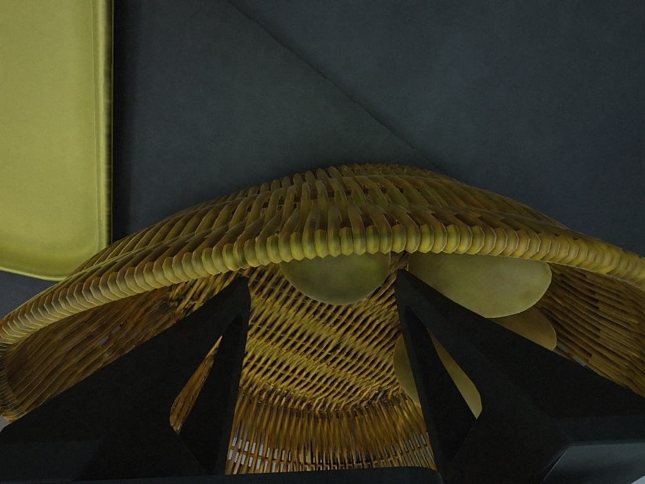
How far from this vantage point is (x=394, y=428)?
0.22 m

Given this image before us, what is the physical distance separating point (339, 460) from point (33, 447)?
9.11 inches

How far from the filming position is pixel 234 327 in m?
0.11

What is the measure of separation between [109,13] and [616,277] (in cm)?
17.1

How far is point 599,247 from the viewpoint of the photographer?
6.6 centimetres

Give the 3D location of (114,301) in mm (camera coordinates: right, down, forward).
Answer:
(-98, 28, 131)

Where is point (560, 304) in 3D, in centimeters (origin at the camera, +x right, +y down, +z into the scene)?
(12.4, 3.3, 14.5)

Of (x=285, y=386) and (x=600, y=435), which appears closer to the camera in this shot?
(x=600, y=435)

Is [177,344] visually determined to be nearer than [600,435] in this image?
No

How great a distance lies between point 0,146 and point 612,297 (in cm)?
26.6

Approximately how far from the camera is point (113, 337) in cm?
13.0

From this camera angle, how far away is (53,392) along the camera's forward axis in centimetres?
10.6

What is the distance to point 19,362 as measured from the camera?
9.1cm

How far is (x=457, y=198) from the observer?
8.5cm

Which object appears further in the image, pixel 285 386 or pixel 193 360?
pixel 285 386

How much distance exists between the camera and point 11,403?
0.300 ft

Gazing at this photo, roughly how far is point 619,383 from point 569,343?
2.3cm
